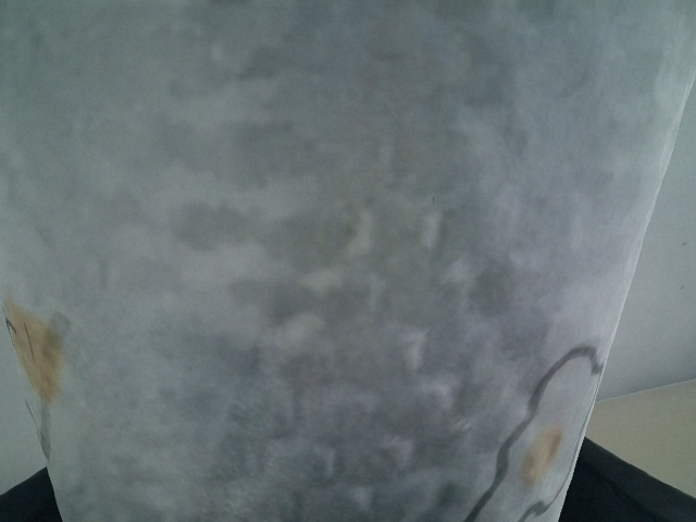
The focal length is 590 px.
Prompt: For pixel (679, 300) and pixel (323, 169), whose distance to the camera is larger?
A) pixel (323, 169)
B) pixel (679, 300)
Response: B

Prompt: For pixel (13, 360) and pixel (178, 298), whose distance to the camera is larger?
A) pixel (178, 298)
B) pixel (13, 360)
Response: B

Prompt: Tell me the distance from the viewpoint to pixel (518, 199).
A) 4.2 cm
B) 7.4 cm
C) 13.1 cm
D) 2.4 cm
Response: A

Prompt: How far is pixel (556, 434) from me, looking through this camera?
A) 6.1 cm
B) 12.2 cm
Response: A

Prompt: distance pixel (178, 298) and pixel (556, 434)
A) 2.5 cm
B) 4.1 cm
Response: B

